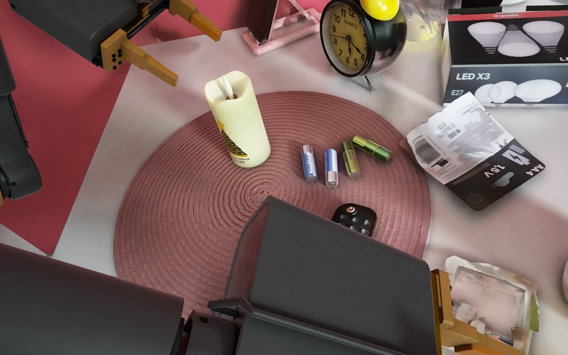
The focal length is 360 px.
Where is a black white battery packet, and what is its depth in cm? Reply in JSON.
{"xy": [478, 163], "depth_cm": 39.1}
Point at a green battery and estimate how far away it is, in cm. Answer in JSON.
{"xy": [376, 151], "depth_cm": 42.6}
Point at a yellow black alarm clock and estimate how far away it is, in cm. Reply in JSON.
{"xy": [380, 43], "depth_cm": 45.2}
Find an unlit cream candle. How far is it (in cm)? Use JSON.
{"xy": [248, 129], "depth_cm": 41.5}
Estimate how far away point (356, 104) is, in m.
0.500
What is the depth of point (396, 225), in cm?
37.6
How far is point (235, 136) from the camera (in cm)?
41.8
